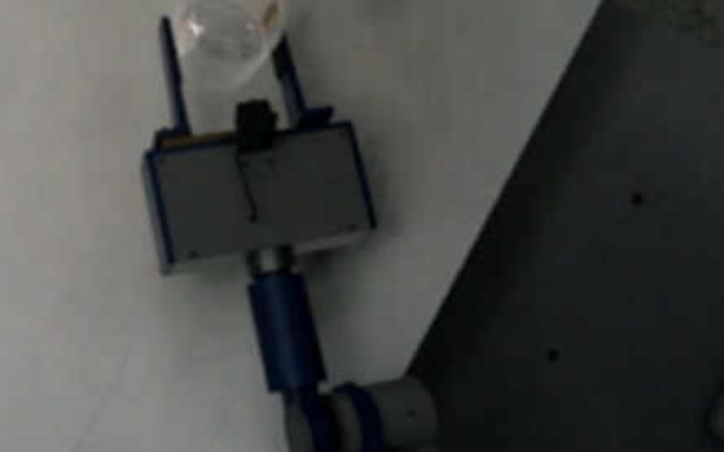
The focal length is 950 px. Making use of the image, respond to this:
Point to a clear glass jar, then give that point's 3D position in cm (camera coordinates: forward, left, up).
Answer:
[218, 10], at (74.0, 11.3, 16.6)

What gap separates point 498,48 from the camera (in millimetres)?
784

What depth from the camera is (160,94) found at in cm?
76.5

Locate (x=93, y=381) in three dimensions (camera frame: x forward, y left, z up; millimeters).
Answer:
(738, 216, -125)

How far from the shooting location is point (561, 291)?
3.288ft

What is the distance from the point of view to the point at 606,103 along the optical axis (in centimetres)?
102.5

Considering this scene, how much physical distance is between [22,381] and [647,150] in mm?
656

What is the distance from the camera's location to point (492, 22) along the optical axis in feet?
2.58

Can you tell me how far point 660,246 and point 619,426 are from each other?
18.4cm

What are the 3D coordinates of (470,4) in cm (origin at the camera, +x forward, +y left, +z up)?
(78.7, -8.1, 17.3)

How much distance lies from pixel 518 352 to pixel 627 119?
0.26 m

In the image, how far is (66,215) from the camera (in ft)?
2.46

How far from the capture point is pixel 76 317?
0.74 m

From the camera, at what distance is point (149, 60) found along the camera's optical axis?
76.8 centimetres
